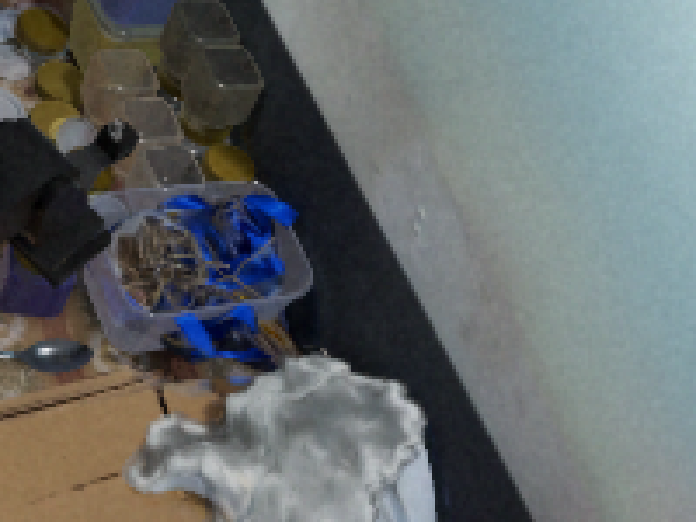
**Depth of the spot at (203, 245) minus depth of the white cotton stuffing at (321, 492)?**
0.7 feet

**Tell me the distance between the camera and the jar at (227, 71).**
4.6 feet

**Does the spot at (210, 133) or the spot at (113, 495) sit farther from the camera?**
the spot at (210, 133)

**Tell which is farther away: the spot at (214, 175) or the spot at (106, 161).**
the spot at (214, 175)

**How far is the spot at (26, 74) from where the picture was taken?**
5.0 feet

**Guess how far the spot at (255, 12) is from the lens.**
4.7 feet

